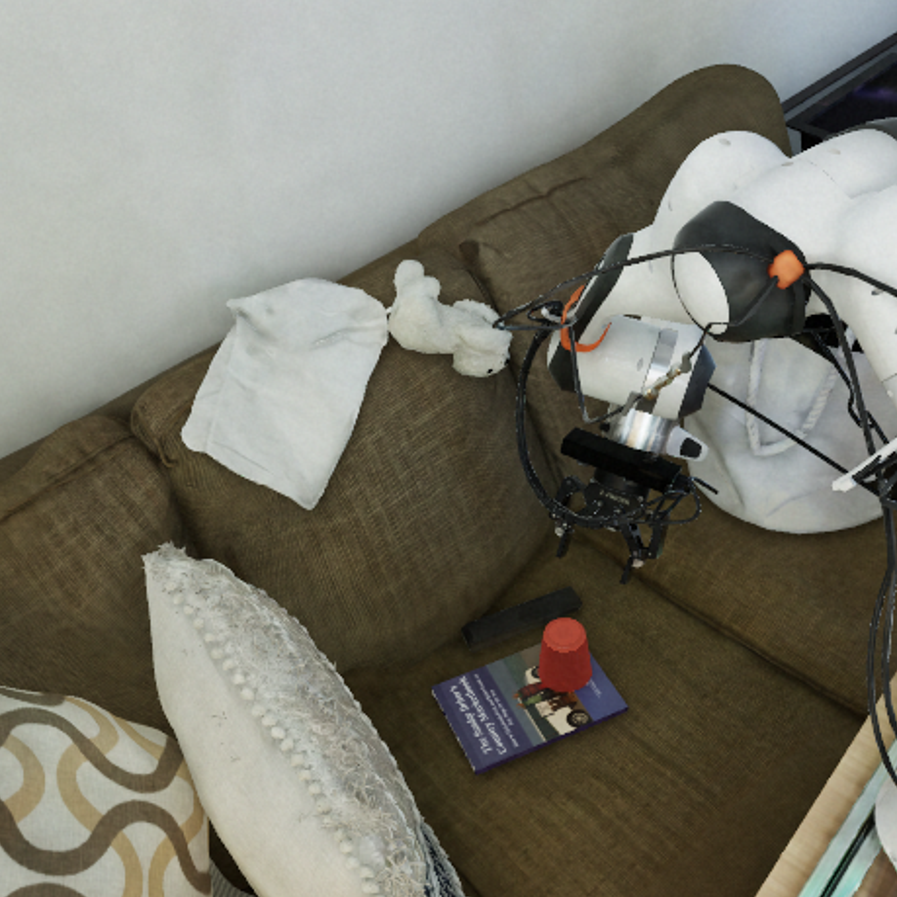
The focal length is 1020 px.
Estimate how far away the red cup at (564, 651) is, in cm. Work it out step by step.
Real span: about 10.3 cm
Opposite edges: (564, 617), (564, 691)
Apparent span = 691 - 617 = 74 px
Depth = focal length * real span / apparent span = 1020 * 10.3 / 74 = 142.0 cm
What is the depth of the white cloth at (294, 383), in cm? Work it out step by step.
Real span: about 18.9 cm
Opposite edges: (215, 353), (359, 408)
Apparent span = sqrt((359 - 215)^2 + (408 - 353)^2) = 154 px
Depth = focal length * real span / apparent span = 1020 * 18.9 / 154 = 125.2 cm
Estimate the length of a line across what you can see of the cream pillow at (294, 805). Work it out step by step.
Real span: about 18.9 cm
Opposite edges: (225, 844), (390, 753)
Apparent span = sqrt((390 - 225)^2 + (844 - 753)^2) = 188 px
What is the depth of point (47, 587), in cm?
114.5
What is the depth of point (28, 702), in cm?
91.1
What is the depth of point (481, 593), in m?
1.50
